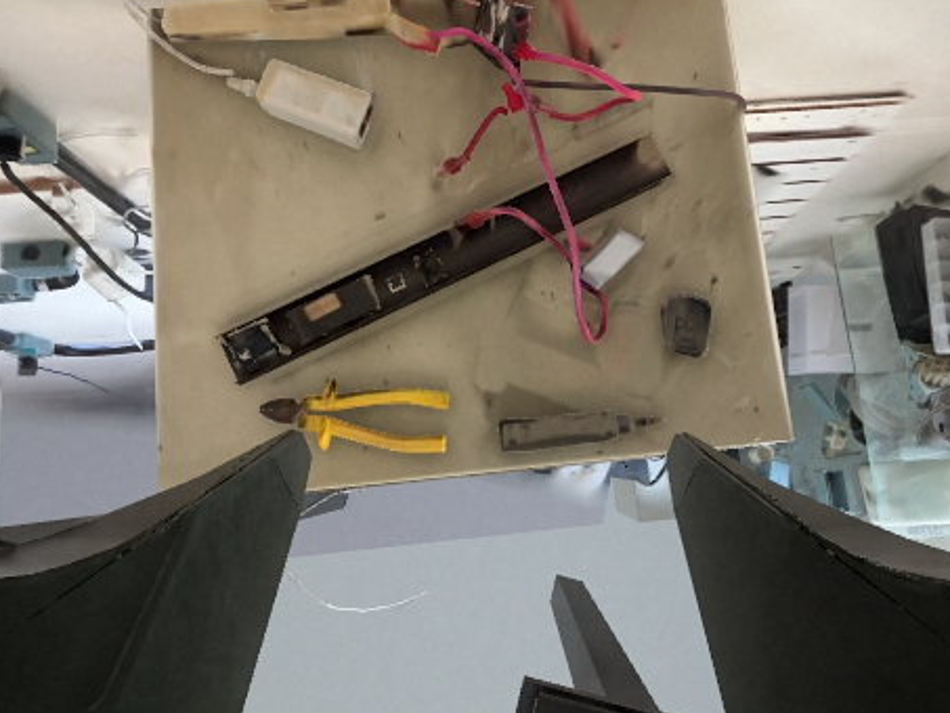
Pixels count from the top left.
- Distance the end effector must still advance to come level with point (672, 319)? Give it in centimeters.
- 31.5cm
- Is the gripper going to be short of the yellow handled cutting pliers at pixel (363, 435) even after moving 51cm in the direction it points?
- Nope
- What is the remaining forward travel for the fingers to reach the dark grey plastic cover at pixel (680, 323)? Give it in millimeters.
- 312mm
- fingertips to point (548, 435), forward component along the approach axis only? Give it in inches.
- 8.7in
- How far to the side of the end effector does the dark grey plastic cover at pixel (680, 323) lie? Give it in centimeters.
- Right 15.1cm
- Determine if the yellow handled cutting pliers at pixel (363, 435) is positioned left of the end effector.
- Yep
